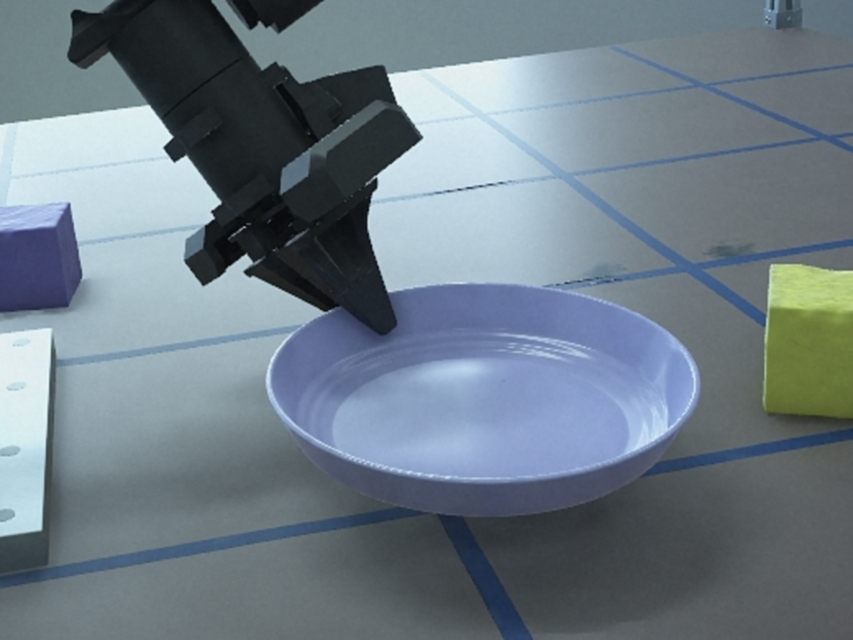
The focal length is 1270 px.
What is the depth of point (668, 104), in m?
1.27
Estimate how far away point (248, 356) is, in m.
0.79
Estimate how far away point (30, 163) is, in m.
1.28
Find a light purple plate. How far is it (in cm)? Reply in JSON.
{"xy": [535, 361], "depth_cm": 65.4}
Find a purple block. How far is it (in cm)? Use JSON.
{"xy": [10, 243], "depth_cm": 87.2}
